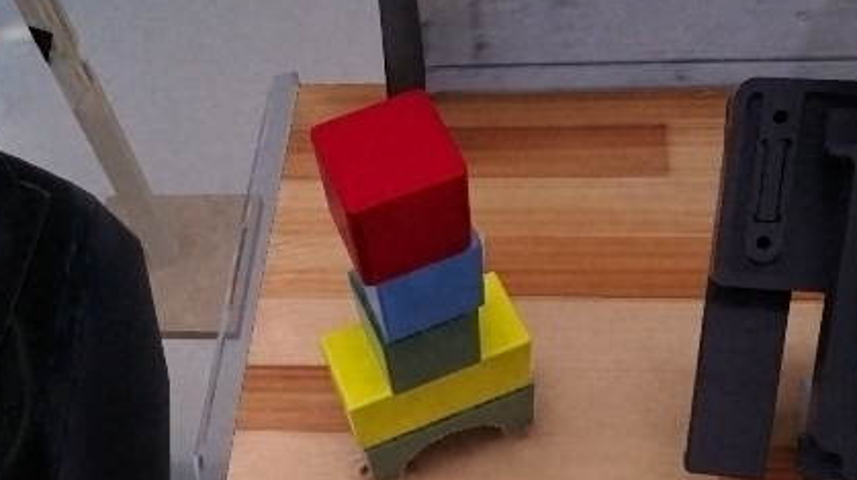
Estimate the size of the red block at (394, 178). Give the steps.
Actual span ≈ 4.0 cm
Opposite edges: (367, 106), (427, 265)
Apparent span = √((427 − 367)² + (265 − 106)²) = 170 px
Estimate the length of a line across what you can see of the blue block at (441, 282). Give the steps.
Actual span ≈ 3.2 cm
Opposite edges: (376, 318), (482, 261)
Apparent span = √((482 − 376)² + (318 − 261)²) = 120 px
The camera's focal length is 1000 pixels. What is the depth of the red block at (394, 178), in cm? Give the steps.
Distance from the camera = focal length × actual span ÷ apparent span = 1000 × 4.0 ÷ 170 = 23.5 cm
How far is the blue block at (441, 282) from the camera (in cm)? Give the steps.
Distance from the camera = focal length × actual span ÷ apparent span = 1000 × 3.2 ÷ 120 = 26.7 cm
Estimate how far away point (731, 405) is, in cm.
26.0
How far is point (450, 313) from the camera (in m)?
0.27
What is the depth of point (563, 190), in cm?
40.4
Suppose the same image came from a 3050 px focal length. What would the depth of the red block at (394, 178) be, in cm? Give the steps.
Distance from the camera = focal length × actual span ÷ apparent span = 3050 × 4.0 ÷ 170 = 71.8 cm
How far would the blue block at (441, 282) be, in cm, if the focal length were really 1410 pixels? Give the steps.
Distance from the camera = focal length × actual span ÷ apparent span = 1410 × 3.2 ÷ 120 = 37.6 cm
